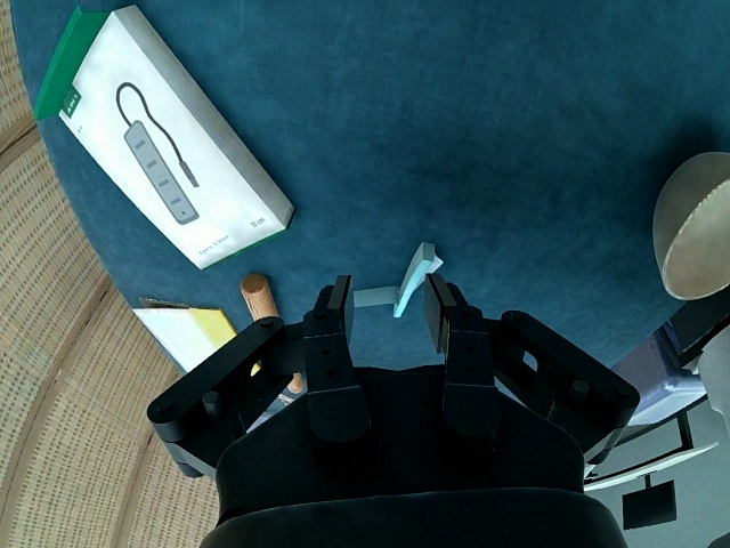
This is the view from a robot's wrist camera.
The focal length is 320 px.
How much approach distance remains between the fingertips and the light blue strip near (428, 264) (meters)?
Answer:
0.077 meters
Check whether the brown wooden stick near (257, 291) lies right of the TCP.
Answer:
no
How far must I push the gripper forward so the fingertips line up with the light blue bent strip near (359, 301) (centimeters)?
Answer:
11.2 centimeters
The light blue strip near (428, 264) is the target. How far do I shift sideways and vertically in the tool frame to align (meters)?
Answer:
right by 0.031 meters, down by 0.011 meters
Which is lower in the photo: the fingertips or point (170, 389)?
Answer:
point (170, 389)
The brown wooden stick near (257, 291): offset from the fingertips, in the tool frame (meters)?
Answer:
left by 0.111 meters, down by 0.051 meters, forward by 0.110 meters
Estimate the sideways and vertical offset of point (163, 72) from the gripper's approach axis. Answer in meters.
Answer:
left by 0.130 meters, up by 0.125 meters
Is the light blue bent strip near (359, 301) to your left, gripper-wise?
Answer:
yes
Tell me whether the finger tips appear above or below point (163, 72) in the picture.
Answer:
below
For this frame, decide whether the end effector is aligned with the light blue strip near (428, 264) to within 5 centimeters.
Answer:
yes
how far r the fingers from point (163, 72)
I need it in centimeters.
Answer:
18.3 centimeters
